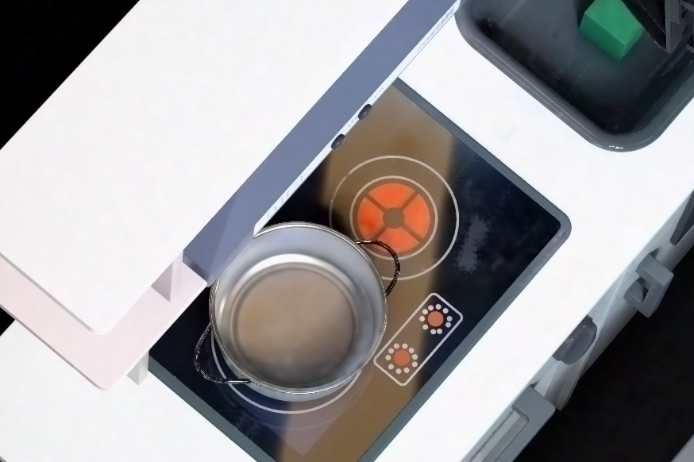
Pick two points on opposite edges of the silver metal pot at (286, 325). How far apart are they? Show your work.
Actual size ≈ 12.3 cm
Edges: (273, 398), (321, 224)
Size in pixels = √((321 − 273)² + (398 − 224)²) = 180 px
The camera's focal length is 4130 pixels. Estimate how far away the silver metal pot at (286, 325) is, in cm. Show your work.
Depth = focal length × actual size ÷ size in pixels = 4130 × 12.3 ÷ 180 = 282.2 cm
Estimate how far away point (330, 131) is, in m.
2.603
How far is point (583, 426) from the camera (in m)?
3.427
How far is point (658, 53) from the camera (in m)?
3.013
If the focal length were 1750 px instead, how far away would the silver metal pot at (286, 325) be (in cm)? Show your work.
Depth = focal length × actual size ÷ size in pixels = 1750 × 12.3 ÷ 180 = 119.6 cm
